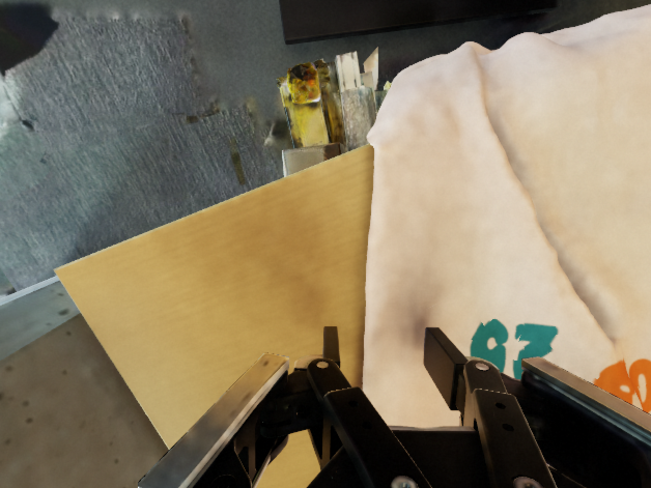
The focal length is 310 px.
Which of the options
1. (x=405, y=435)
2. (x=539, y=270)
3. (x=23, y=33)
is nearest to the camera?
(x=405, y=435)

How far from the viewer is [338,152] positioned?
472 millimetres

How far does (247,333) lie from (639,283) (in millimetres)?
221

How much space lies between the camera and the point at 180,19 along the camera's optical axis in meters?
0.782

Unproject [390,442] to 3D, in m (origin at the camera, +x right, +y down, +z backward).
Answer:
(0.016, 0.048, -0.074)

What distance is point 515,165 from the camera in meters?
0.155

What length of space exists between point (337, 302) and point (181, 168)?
2.783 feet

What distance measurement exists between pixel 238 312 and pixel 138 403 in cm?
10.2

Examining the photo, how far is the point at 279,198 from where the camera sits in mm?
165

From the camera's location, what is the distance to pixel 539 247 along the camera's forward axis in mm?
153

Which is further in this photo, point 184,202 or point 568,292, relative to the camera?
point 184,202

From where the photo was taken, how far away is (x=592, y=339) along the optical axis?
0.168 metres

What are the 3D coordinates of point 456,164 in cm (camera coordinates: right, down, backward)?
(6.5, -4.0, -15.1)

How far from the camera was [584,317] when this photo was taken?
0.167 meters

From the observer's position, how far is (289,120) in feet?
1.728

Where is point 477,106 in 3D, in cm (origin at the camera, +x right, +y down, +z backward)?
(7.3, -6.7, -14.7)

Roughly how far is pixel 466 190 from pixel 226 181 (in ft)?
2.717

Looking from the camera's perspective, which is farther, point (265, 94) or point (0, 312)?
point (265, 94)

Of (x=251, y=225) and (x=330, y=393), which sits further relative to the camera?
(x=251, y=225)

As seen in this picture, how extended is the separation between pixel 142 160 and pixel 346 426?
38.99 inches

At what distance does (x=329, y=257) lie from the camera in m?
0.174

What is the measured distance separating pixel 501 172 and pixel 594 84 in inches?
2.28

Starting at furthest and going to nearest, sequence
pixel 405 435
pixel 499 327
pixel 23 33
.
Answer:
pixel 23 33 > pixel 499 327 > pixel 405 435
